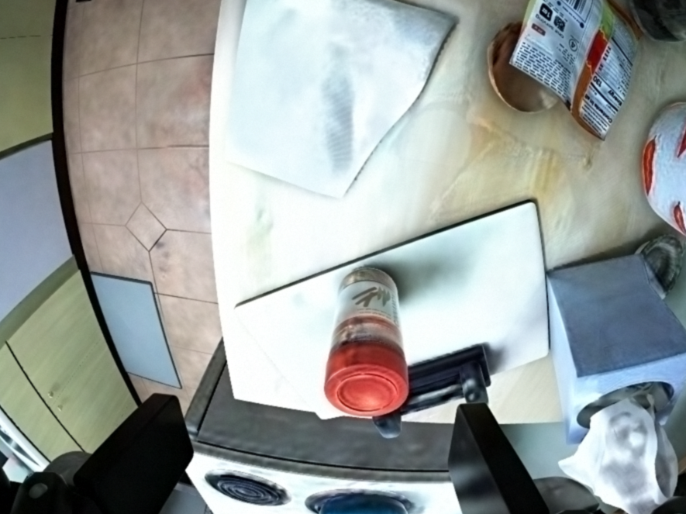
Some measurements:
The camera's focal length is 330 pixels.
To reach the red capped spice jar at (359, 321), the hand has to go right.
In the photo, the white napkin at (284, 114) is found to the left of the gripper.
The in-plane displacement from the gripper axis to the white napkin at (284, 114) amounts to 4.2 cm left and 12.9 cm up.
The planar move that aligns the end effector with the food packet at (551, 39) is 13.7 cm right and 17.9 cm up.
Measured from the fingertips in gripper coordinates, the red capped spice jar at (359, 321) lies 1.2 cm right, 1.8 cm down and 13.6 cm forward.
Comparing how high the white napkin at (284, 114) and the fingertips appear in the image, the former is higher.
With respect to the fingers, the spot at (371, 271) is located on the right.
